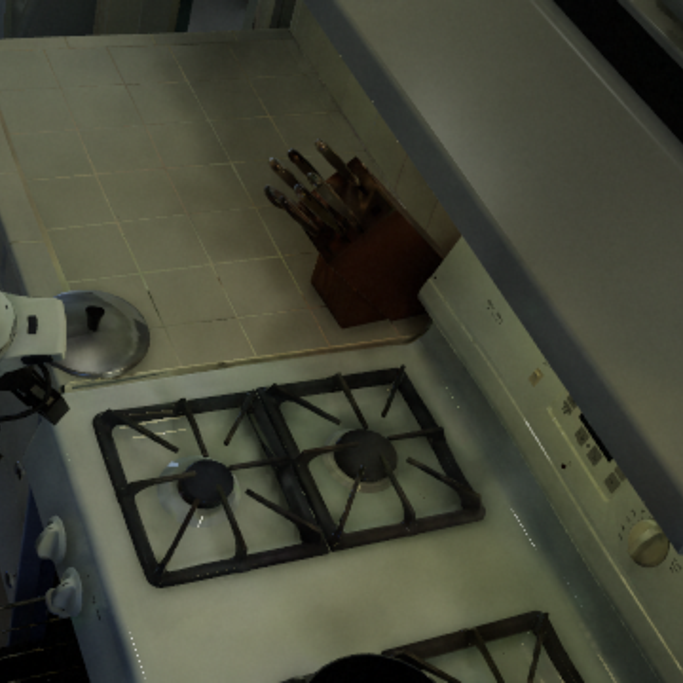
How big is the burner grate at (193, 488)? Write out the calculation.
Physical size ≈ 22.7 cm
Endpoints: (121, 513), (290, 457)
Apparent size = sqrt((290 - 121)^2 + (513 - 457)^2) = 178 px
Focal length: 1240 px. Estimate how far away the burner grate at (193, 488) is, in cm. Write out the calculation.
Distance = focal length * physical size / apparent size = 1240 * 22.7 / 178 = 158.1 cm
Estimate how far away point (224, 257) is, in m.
1.829
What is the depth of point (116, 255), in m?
1.788
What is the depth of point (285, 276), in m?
1.825
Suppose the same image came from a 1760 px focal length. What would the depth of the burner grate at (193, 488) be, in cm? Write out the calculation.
Distance = focal length * physical size / apparent size = 1760 * 22.7 / 178 = 224.4 cm
